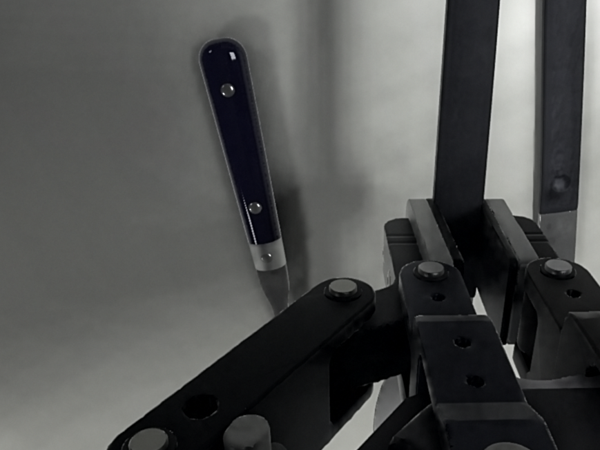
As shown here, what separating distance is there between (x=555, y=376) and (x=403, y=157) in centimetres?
11.8

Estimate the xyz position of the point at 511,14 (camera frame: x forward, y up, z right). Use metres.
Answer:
(0.192, 0.065, 0.065)

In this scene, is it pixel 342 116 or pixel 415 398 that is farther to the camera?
pixel 342 116

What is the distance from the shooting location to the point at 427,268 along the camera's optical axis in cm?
12.2

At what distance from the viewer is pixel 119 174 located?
0.725 feet

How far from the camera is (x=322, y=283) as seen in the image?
0.396 feet

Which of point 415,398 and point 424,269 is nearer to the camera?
point 415,398

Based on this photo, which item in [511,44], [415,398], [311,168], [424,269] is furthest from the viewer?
[311,168]

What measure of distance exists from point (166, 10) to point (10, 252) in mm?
107

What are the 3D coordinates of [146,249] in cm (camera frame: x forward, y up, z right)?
(23.3, -0.9, -5.6)

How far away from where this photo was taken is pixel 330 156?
21.4cm

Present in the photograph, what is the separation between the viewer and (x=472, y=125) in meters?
0.147

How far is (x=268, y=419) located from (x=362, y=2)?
0.141 m

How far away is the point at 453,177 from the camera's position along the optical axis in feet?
0.501

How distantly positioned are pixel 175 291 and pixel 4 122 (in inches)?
3.21

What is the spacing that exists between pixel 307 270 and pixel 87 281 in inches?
3.28

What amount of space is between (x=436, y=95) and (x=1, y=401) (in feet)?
0.706

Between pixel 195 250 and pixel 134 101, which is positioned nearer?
pixel 134 101

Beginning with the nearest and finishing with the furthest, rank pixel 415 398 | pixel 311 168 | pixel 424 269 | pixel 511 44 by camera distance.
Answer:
pixel 415 398 → pixel 424 269 → pixel 511 44 → pixel 311 168

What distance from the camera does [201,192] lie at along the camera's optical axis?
8.75 inches

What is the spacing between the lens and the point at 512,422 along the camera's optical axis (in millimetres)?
74

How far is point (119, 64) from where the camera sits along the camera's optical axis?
0.205 m

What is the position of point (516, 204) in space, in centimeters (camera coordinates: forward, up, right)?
(21.8, 0.7, 7.7)
